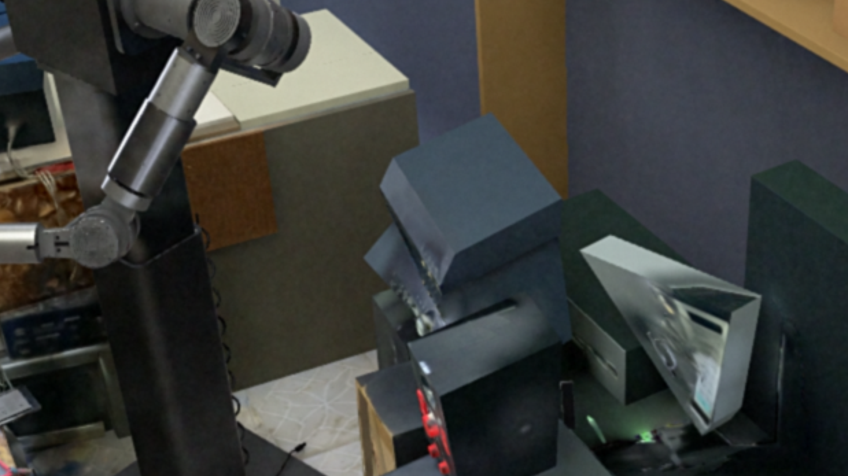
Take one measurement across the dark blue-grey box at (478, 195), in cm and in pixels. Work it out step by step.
Actual span ≈ 25.3 cm
Endpoints: (405, 233), (535, 166)
Span in the image = √((535 - 405)² + (233 - 166)²) = 146 px
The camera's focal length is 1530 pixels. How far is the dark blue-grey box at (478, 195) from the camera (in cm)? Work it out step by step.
Depth = focal length × actual span / span in the image = 1530 × 25.3 / 146 = 265.1 cm
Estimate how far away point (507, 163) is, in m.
2.609
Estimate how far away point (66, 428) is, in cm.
340.1
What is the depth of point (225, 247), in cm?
332.9
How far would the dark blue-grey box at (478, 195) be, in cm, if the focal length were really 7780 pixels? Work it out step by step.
Depth = focal length × actual span / span in the image = 7780 × 25.3 / 146 = 1348.2 cm
